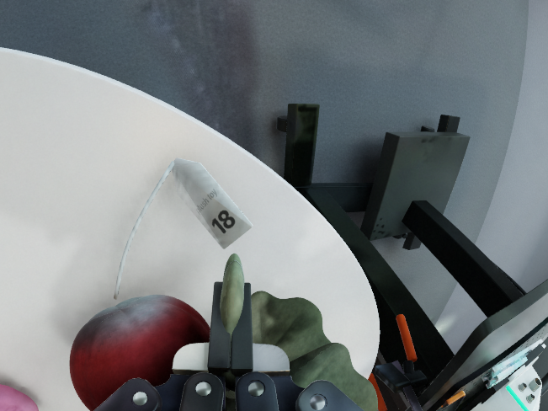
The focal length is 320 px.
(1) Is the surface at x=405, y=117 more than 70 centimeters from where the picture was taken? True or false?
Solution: True.
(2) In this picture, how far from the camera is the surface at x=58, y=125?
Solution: Estimated at 11.8 centimeters.
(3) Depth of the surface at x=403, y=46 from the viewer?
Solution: That's 98.0 centimeters.
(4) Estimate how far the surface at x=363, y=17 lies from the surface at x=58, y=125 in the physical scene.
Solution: Best guess: 103.5 centimeters.
